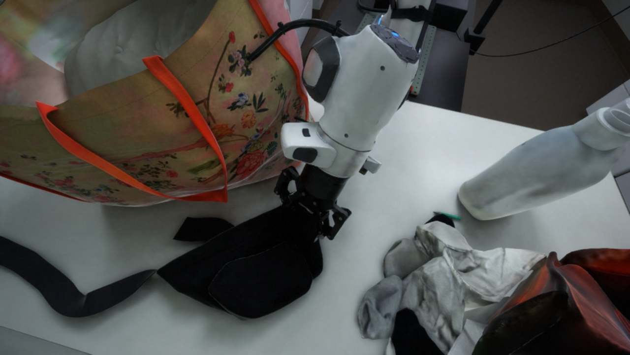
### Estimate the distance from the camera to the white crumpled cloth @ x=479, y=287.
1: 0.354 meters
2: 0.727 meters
1

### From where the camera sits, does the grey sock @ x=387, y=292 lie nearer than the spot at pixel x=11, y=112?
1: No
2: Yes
1

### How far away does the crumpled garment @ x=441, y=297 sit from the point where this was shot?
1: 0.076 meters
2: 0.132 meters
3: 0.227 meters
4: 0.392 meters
4

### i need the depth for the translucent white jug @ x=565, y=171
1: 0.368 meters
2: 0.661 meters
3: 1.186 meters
1

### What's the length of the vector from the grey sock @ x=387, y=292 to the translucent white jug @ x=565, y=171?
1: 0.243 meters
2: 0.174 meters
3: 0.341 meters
3

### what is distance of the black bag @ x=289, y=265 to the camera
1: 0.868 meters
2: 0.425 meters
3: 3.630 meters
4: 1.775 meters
2

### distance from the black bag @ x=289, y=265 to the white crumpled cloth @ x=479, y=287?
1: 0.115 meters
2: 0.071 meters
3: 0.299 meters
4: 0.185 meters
3

